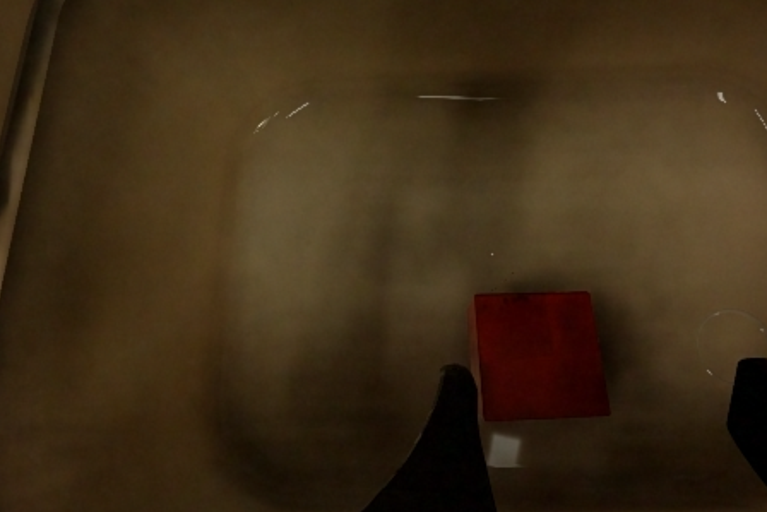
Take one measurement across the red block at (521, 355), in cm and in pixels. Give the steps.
Actual span ≈ 5.4 cm
Opposite edges: (471, 358), (600, 352)
Span in the image = √((600 − 471)² + (358 − 352)²) = 129 px
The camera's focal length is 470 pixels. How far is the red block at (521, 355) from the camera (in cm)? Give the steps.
Depth = focal length × actual span / span in the image = 470 × 5.4 / 129 = 19.7 cm
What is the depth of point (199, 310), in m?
0.222
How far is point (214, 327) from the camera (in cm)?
23.4
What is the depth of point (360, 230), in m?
0.255
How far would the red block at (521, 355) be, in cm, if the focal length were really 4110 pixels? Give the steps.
Depth = focal length × actual span / span in the image = 4110 × 5.4 / 129 = 172.0 cm
